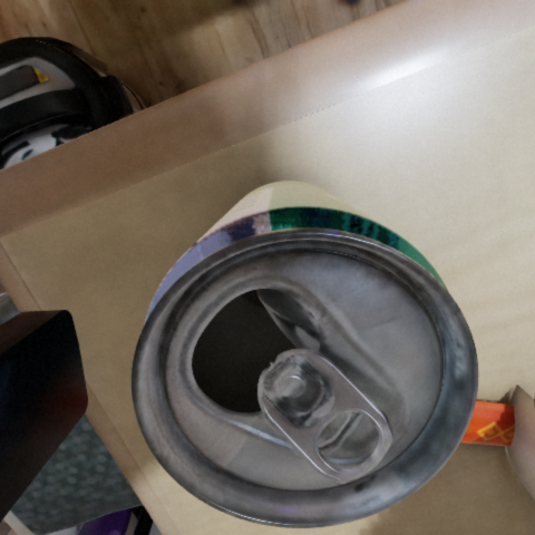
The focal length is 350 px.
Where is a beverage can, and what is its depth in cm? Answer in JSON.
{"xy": [293, 369], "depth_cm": 5.5}
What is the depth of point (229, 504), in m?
0.060
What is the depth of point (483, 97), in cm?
13.8
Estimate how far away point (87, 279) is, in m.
0.159
